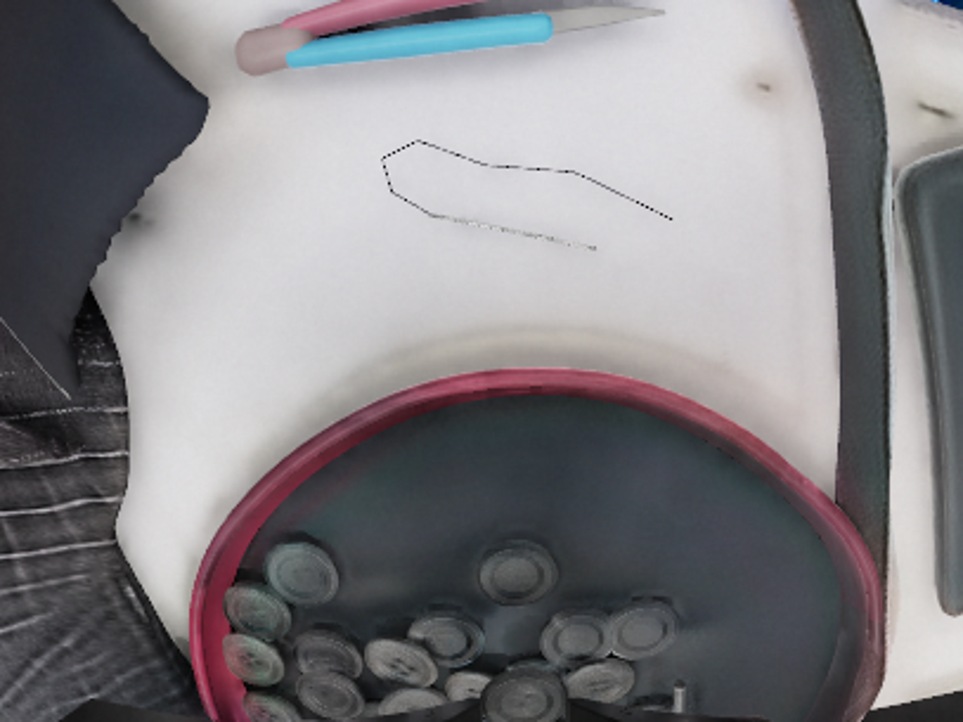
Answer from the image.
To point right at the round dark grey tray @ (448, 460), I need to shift 0.02 m to the left and 0.07 m up.
